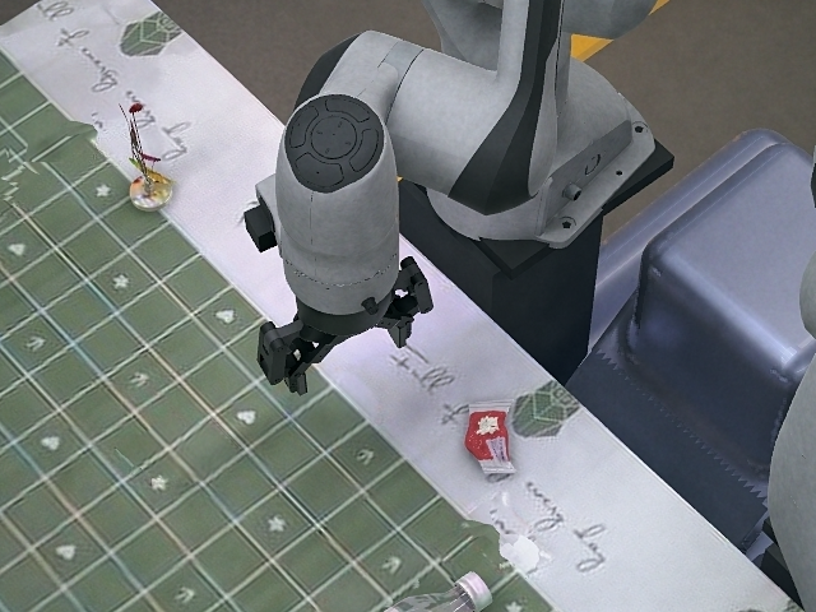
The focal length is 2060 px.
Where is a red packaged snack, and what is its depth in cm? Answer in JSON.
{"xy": [492, 441], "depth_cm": 180.2}
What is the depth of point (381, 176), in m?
1.419
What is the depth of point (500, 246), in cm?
190.4
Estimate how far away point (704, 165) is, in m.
2.406
